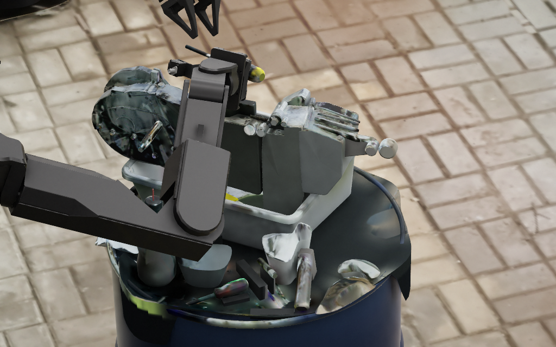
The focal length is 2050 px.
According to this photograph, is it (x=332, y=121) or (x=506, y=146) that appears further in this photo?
(x=506, y=146)

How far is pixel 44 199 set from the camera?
126.41 inches

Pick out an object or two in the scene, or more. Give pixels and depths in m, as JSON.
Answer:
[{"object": "hammer", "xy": [308, 274], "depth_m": 3.652}]

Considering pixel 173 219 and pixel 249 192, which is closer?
pixel 173 219

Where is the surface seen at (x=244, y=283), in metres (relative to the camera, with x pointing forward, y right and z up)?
(3.668, -0.060, -0.197)

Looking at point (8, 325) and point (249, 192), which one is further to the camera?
point (8, 325)

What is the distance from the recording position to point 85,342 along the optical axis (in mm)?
4902

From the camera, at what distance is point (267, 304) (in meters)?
3.666

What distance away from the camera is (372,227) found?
385.0 centimetres

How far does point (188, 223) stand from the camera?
3.264 metres

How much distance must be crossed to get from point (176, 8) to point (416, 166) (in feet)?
5.980

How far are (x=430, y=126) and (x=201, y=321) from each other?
6.929ft

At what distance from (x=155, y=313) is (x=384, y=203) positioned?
0.525 m

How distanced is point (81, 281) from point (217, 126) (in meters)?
1.768

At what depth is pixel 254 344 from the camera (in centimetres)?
363.6

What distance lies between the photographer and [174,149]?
338.7 centimetres

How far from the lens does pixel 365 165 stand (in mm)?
5475

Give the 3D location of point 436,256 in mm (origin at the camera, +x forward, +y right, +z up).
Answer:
(5138, 399, -209)
